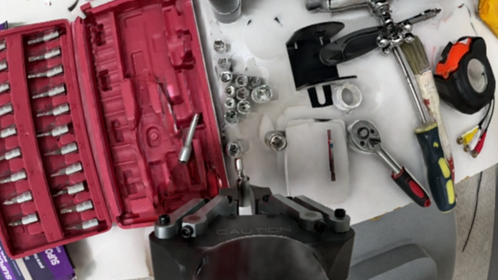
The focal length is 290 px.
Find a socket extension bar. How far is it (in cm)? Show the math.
Location: (182, 156)
Edges: (181, 163), (199, 113)
Apparent size = √((199 − 181)² + (163 − 113)²) = 53 px
Actual size ≈ 5.0 cm
Distance = focal length × actual size / apparent size = 290 × 5.0 / 53 = 27.4 cm
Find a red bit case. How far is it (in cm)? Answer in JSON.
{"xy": [80, 168], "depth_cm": 26.7}
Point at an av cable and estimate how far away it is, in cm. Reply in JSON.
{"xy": [472, 140], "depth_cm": 27.3}
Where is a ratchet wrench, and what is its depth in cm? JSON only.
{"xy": [355, 134], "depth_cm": 26.4}
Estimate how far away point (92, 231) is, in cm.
27.3
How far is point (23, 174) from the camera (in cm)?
23.6
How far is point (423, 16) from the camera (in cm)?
25.3
